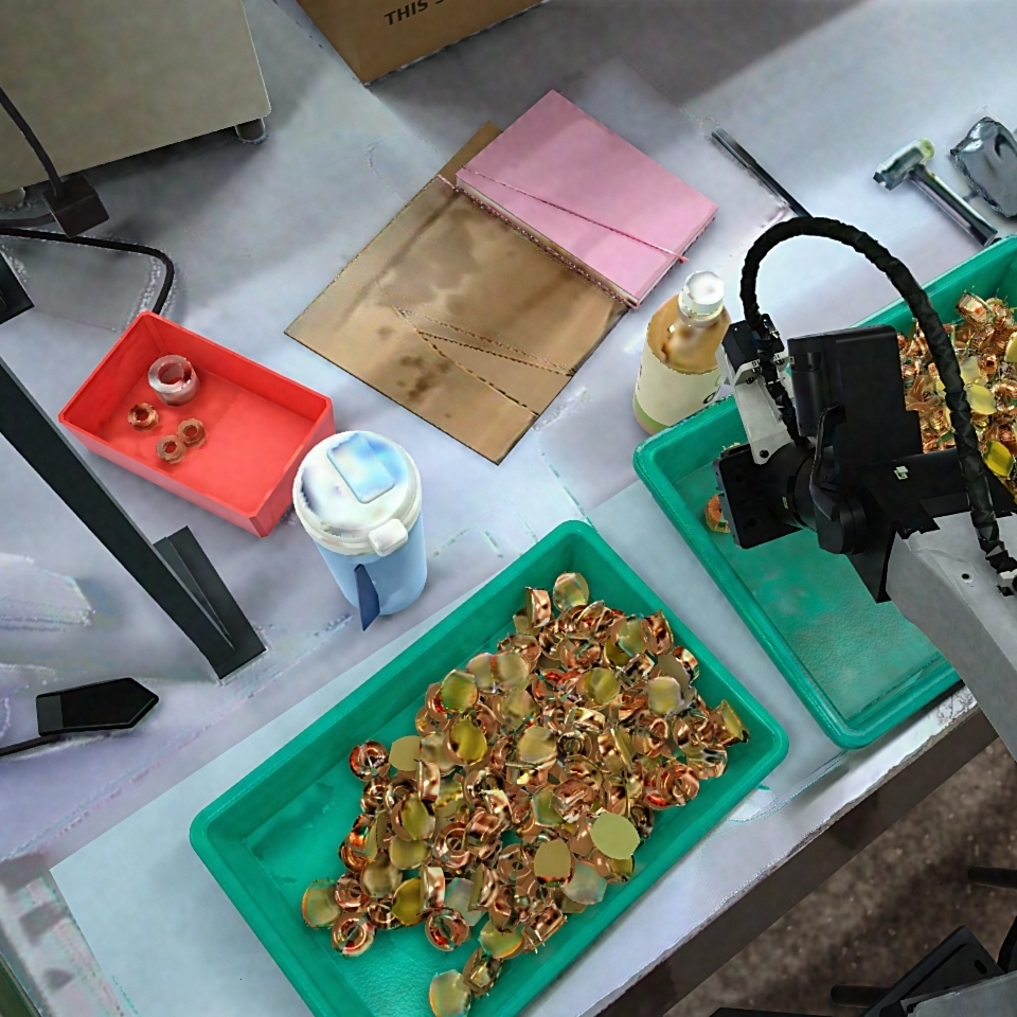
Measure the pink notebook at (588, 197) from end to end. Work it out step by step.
True size: about 22.1 cm
Edges: (500, 135), (682, 263)
Size in pixels = sqrt((682 - 500)^2 + (263 - 135)^2) = 223 px
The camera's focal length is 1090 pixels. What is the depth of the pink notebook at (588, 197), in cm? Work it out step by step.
Depth = focal length * true size / size in pixels = 1090 * 22.1 / 223 = 108.0 cm
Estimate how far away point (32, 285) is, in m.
1.001
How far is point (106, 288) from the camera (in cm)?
100.2
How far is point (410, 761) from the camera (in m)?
0.812
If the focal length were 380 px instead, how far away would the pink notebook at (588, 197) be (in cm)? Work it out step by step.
Depth = focal length * true size / size in pixels = 380 * 22.1 / 223 = 37.7 cm
